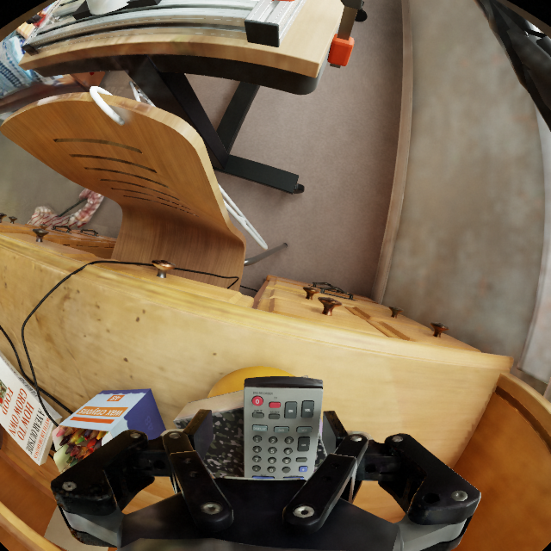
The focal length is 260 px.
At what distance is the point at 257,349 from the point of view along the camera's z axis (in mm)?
237

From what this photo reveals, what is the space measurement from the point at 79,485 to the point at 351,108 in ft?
3.980

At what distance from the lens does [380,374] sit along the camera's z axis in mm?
237

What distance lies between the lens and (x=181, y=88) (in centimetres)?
37.9

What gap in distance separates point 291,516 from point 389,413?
0.239 meters

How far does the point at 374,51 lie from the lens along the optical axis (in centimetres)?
88.9

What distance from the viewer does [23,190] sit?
95.9 centimetres

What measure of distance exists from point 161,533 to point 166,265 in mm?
302

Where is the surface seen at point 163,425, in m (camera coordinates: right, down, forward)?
(-0.124, 0.166, 0.242)

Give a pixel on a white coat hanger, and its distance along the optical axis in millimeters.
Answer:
[252, 233], 363 millimeters

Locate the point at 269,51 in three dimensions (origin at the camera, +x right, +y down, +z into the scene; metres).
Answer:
(-0.006, -0.249, 0.220)

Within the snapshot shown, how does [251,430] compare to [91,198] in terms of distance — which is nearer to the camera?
[251,430]

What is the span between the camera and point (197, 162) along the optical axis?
202 millimetres

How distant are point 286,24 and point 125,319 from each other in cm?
37.0

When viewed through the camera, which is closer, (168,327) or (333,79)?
(168,327)

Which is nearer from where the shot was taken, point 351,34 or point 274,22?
point 274,22

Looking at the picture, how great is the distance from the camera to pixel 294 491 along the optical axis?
6.9cm

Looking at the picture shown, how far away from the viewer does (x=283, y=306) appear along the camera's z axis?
13.12 inches
